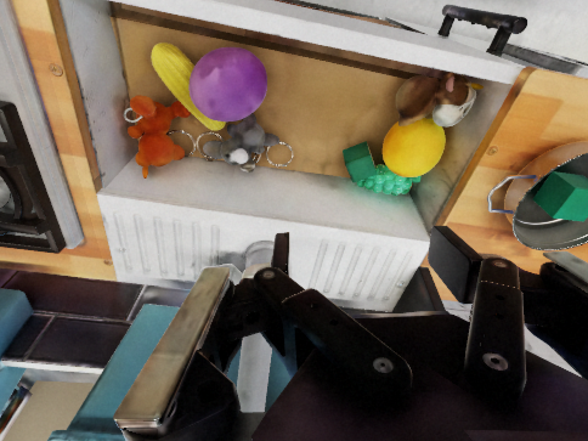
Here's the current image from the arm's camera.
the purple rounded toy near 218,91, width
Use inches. Just about 2.6 inches.
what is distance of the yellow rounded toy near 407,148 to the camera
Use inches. The depth is 11.7 inches.
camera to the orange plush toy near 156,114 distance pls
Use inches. Its depth is about 12.0 inches.
